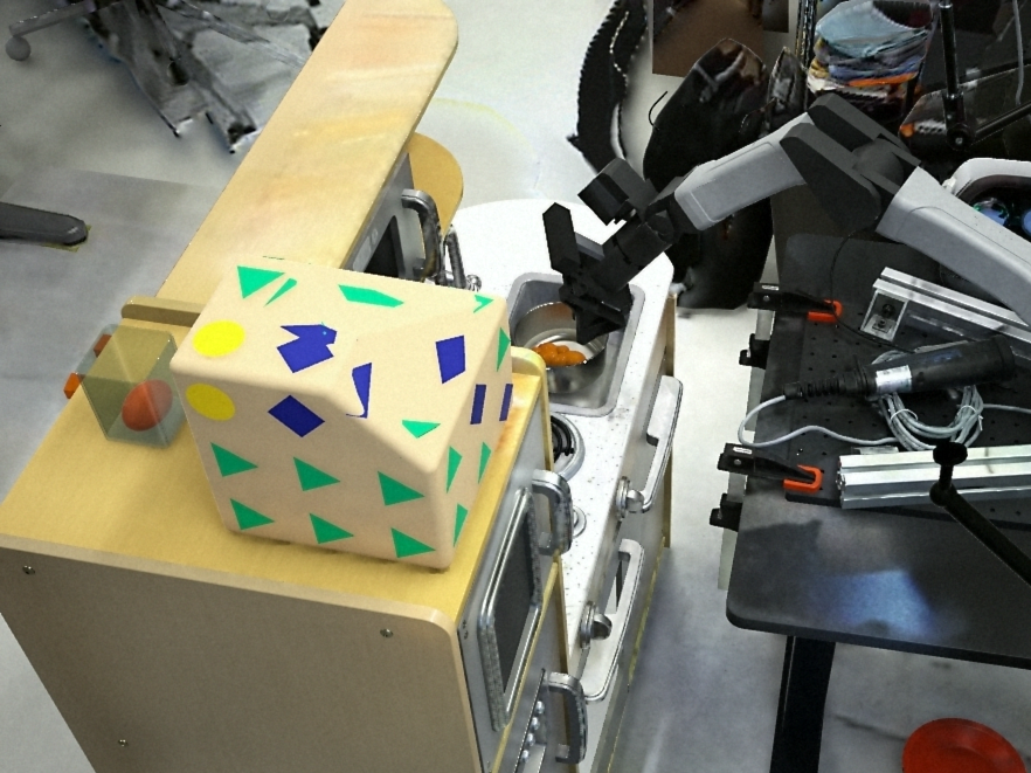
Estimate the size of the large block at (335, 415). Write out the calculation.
Actual size ≈ 20.6 cm
Edge pixels: (312, 545), (361, 272)
Size in the image = √((361 − 312)² + (545 − 272)²) = 277 px
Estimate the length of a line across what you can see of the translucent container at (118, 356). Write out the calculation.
Actual size ≈ 9.5 cm
Edge pixels: (123, 443), (139, 327)
Size in the image = √((139 − 123)² + (443 − 327)²) = 117 px
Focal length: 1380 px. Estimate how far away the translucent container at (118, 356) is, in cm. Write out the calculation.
Depth = focal length × actual size ÷ size in the image = 1380 × 9.5 ÷ 117 = 112.1 cm
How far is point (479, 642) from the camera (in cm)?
107.4
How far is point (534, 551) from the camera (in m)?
1.201
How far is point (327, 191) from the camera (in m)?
1.371
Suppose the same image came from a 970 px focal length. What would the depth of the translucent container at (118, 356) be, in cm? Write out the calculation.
Depth = focal length × actual size ÷ size in the image = 970 × 9.5 ÷ 117 = 78.8 cm
